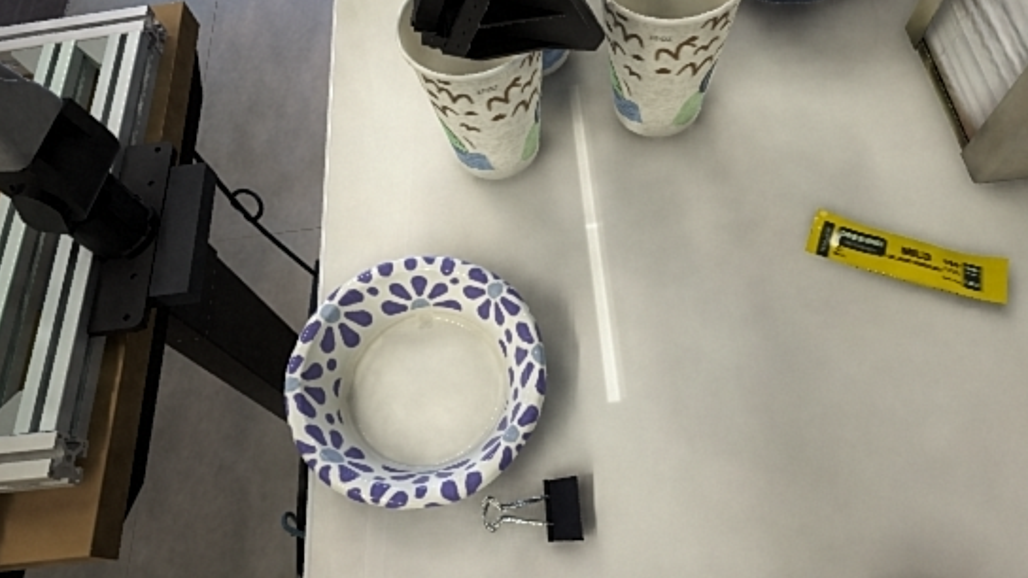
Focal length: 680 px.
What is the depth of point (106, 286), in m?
0.603
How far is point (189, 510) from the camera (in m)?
1.293
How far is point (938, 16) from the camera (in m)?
0.457
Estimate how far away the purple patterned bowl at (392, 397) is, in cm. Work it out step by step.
True size ≈ 14.9 cm
Opposite edges: (285, 383), (545, 383)
Size in the image = 545 - 285 = 260 px
Distance = focal length · true size / size in the image = 680 · 14.9 / 260 = 39.0 cm
